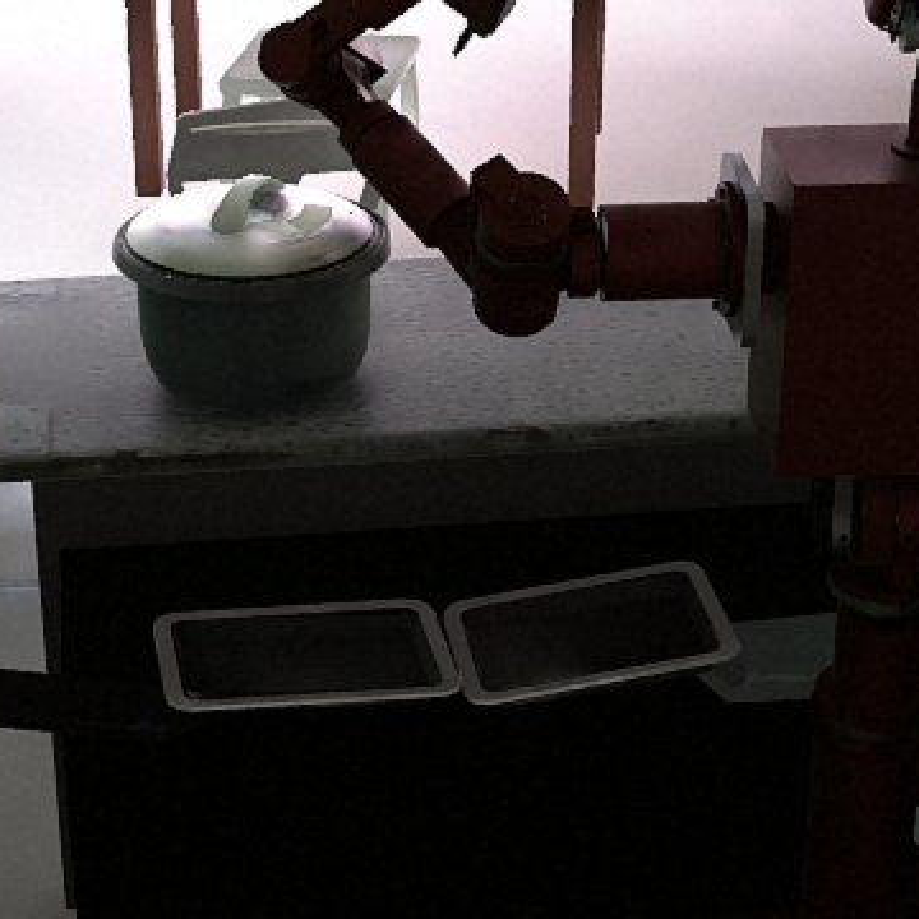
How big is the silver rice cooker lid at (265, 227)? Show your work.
Physical size ≈ 28.1 cm
Edge pixels: (120, 240), (372, 219)
Apparent size = sqrt((372 - 120)^2 + (240 - 219)^2) = 253 px
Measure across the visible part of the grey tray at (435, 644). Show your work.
Physical size ≈ 33.7 cm
Edge pixels: (158, 663), (446, 646)
Apparent size = sqrt((446 - 158)^2 + (663 - 646)^2) = 289 px
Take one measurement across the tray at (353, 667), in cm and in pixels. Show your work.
Physical size ≈ 29.5 cm
Edge pixels: (181, 661), (431, 646)
Apparent size = sqrt((431 - 181)^2 + (661 - 646)^2) = 250 px
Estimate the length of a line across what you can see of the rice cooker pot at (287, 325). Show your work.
Physical size ≈ 25.8 cm
Edge pixels: (137, 312), (369, 300)
Apparent size = sqrt((369 - 137)^2 + (312 - 300)^2) = 232 px
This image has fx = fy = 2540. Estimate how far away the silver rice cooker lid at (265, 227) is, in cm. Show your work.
Distance from the camera = focal length * physical size / apparent size = 2540 * 28.1 / 253 = 282.1 cm
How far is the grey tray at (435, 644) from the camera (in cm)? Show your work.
Distance from the camera = focal length * physical size / apparent size = 2540 * 33.7 / 289 = 296.2 cm
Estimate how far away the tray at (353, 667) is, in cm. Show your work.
Distance from the camera = focal length * physical size / apparent size = 2540 * 29.5 / 250 = 299.7 cm
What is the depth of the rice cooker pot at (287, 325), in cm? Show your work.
Distance from the camera = focal length * physical size / apparent size = 2540 * 25.8 / 232 = 282.5 cm
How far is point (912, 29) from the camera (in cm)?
232.5
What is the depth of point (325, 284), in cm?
271.3
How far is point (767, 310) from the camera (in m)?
2.465
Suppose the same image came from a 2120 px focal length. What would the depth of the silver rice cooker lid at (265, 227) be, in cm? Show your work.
Distance from the camera = focal length * physical size / apparent size = 2120 * 28.1 / 253 = 235.5 cm
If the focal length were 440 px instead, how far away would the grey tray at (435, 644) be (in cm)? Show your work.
Distance from the camera = focal length * physical size / apparent size = 440 * 33.7 / 289 = 51.3 cm
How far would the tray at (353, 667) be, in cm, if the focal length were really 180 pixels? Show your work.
Distance from the camera = focal length * physical size / apparent size = 180 * 29.5 / 250 = 21.2 cm
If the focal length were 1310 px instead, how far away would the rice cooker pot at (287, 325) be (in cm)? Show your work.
Distance from the camera = focal length * physical size / apparent size = 1310 * 25.8 / 232 = 145.7 cm
